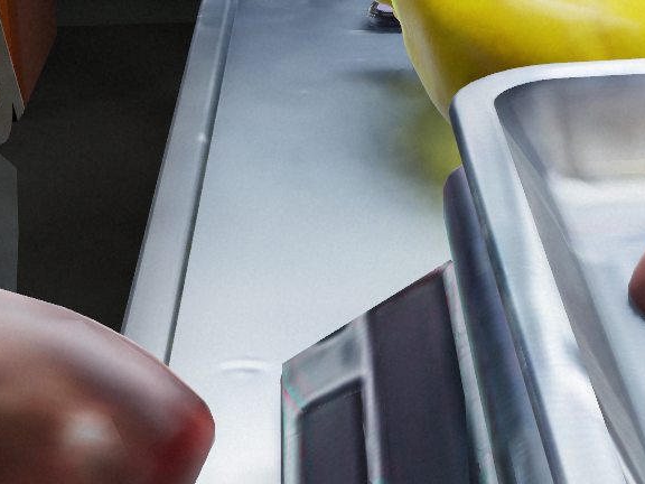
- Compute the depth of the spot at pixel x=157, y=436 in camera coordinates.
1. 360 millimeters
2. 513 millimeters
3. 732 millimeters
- 1.
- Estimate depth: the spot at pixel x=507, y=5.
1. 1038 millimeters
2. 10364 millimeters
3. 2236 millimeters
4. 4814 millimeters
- 1.
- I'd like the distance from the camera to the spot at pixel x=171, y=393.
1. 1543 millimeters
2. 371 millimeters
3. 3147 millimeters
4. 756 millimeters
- 2.
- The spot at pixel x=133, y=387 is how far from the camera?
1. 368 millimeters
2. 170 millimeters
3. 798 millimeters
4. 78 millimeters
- 1.
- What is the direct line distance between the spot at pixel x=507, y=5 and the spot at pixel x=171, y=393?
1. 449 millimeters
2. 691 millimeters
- 2.
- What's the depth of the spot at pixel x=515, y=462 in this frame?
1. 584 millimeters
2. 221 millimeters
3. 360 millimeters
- 1.
